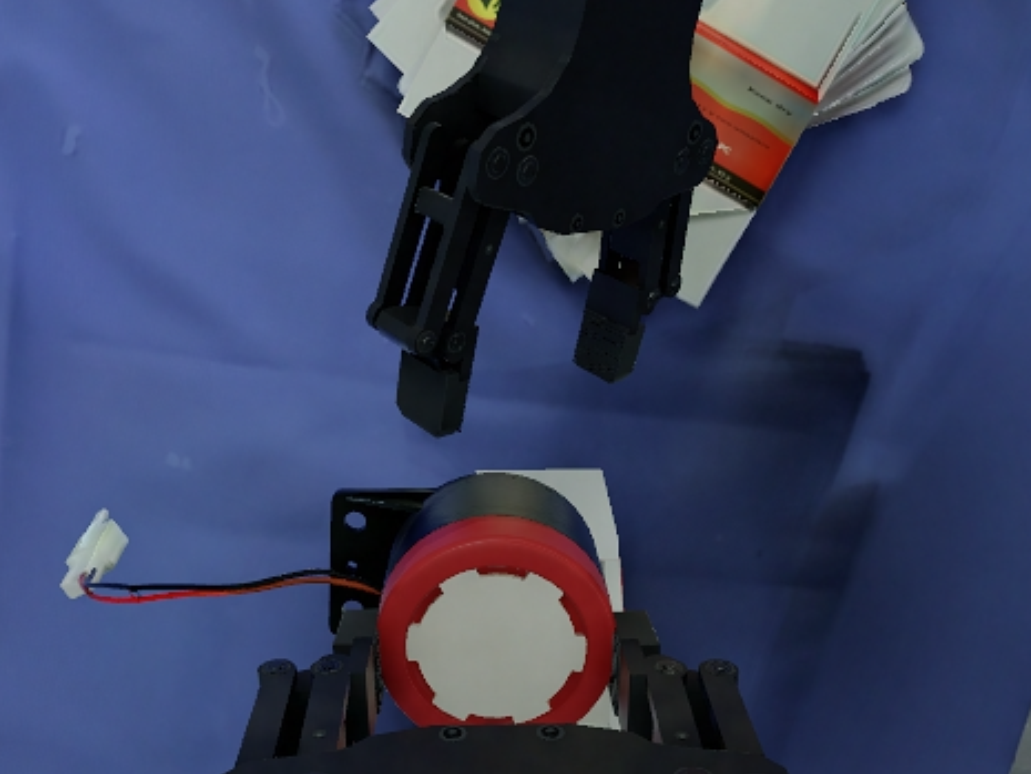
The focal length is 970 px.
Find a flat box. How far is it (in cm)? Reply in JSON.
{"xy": [395, 32], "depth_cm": 35.8}
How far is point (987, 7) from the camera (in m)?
0.371
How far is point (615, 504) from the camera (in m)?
0.398
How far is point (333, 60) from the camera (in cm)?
37.4
